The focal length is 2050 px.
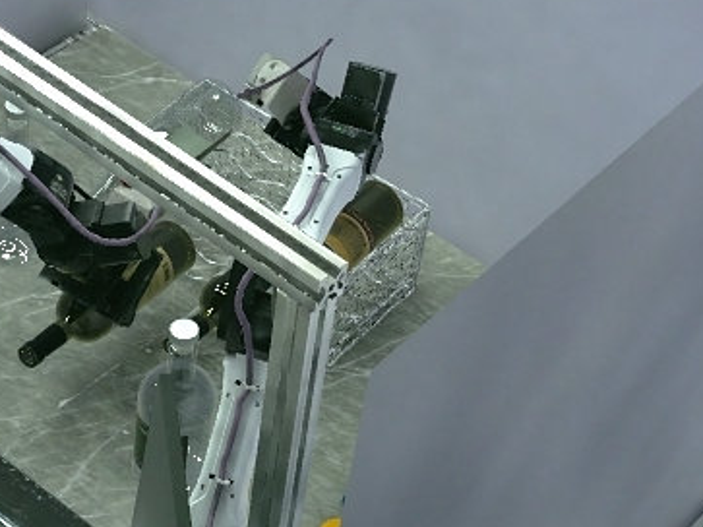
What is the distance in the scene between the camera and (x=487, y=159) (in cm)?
270.6

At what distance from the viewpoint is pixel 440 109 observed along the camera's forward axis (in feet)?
8.92

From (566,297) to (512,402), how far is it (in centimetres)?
9.8

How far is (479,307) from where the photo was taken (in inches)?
58.78

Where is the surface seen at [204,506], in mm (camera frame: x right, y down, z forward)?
(-155, 255, 2140)

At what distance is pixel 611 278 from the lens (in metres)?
1.73

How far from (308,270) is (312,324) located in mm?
45

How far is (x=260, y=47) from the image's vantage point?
9.466 feet

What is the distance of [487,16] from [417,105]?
0.20 metres

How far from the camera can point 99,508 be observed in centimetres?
237.9

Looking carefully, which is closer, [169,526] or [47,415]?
[169,526]

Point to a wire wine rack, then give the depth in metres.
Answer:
[417, 272], 2.701 metres

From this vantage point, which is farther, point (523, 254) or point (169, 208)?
point (523, 254)

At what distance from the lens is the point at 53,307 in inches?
102.87

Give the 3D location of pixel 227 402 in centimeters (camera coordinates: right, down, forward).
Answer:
(-12.9, 14.5, 213.0)

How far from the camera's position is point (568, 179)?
262.6 cm

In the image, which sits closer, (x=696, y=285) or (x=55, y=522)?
(x=696, y=285)

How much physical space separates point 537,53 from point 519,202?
229 mm
